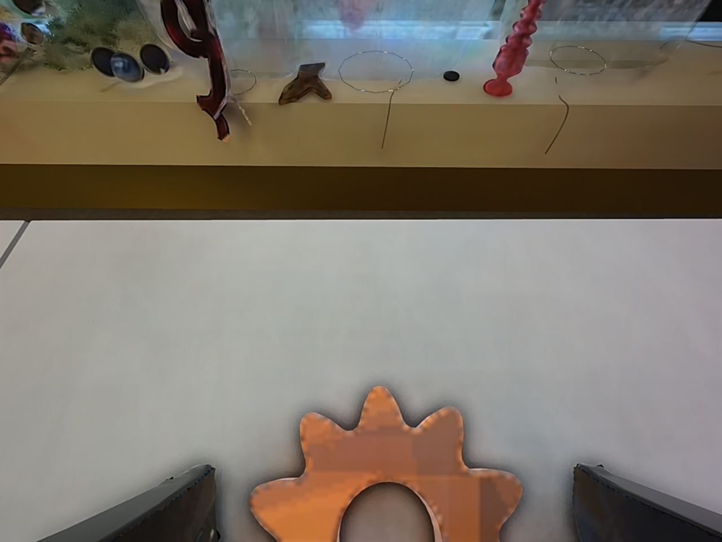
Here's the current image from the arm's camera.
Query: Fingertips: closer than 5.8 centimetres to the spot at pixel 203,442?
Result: yes
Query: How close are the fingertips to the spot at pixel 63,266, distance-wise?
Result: 11.5 centimetres
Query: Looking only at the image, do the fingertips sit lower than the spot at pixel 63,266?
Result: yes
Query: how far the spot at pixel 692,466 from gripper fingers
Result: 6.9 centimetres
